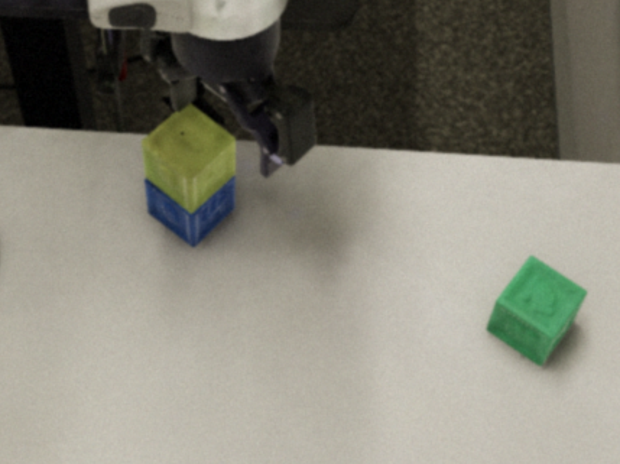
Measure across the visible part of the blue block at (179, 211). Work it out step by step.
Actual size ≈ 7.1 cm
Edges: (148, 213), (232, 210)
Apparent size = √((232 − 148)² + (213 − 210)²) = 84 px
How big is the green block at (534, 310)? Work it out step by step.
Actual size ≈ 7.4 cm
Edges: (510, 346), (560, 273)
Apparent size = √((560 − 510)² + (346 − 273)²) = 88 px
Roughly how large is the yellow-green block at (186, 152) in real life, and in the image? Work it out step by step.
Actual size ≈ 7.5 cm
Edges: (159, 125), (221, 187)
Apparent size = √((221 − 159)² + (187 − 125)²) = 88 px
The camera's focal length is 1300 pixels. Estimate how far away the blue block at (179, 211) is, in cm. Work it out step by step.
Depth = focal length × actual size ÷ apparent size = 1300 × 7.1 ÷ 84 = 109.9 cm
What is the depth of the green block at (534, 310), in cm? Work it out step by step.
Depth = focal length × actual size ÷ apparent size = 1300 × 7.4 ÷ 88 = 109.3 cm
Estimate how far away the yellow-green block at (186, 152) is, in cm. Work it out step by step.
Depth = focal length × actual size ÷ apparent size = 1300 × 7.5 ÷ 88 = 110.8 cm
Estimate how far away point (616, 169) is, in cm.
116.7
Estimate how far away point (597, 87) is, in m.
1.799
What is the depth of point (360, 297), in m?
1.082
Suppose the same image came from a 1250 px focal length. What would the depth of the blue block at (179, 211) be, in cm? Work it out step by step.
Depth = focal length × actual size ÷ apparent size = 1250 × 7.1 ÷ 84 = 105.7 cm
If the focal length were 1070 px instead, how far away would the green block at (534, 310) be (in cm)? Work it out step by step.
Depth = focal length × actual size ÷ apparent size = 1070 × 7.4 ÷ 88 = 90.0 cm
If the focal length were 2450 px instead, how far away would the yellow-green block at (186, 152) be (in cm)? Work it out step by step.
Depth = focal length × actual size ÷ apparent size = 2450 × 7.5 ÷ 88 = 208.8 cm
